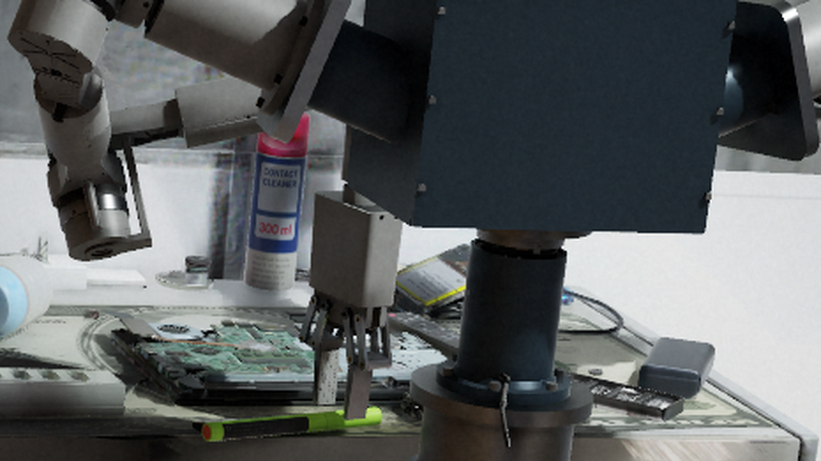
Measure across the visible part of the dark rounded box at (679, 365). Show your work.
True size ~ 7.1 cm
Endpoints: (646, 358), (709, 373)
Size in pixels = sqrt((709 - 646)**2 + (373 - 358)**2) = 65 px
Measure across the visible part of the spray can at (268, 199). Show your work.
True size ~ 5.9 cm
Endpoints: (250, 198), (301, 203)
Size in pixels = sqrt((301 - 250)**2 + (203 - 198)**2) = 51 px
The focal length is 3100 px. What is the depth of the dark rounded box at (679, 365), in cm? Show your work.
Depth = focal length * true size / size in pixels = 3100 * 7.1 / 65 = 338.6 cm
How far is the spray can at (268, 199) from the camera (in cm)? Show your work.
Depth = focal length * true size / size in pixels = 3100 * 5.9 / 51 = 358.6 cm
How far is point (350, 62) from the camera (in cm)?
255.5
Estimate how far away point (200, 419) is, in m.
3.018
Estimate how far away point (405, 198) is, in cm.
257.7
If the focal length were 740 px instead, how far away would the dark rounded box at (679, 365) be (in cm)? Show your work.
Depth = focal length * true size / size in pixels = 740 * 7.1 / 65 = 80.8 cm
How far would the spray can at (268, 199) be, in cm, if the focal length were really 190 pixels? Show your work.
Depth = focal length * true size / size in pixels = 190 * 5.9 / 51 = 22.0 cm
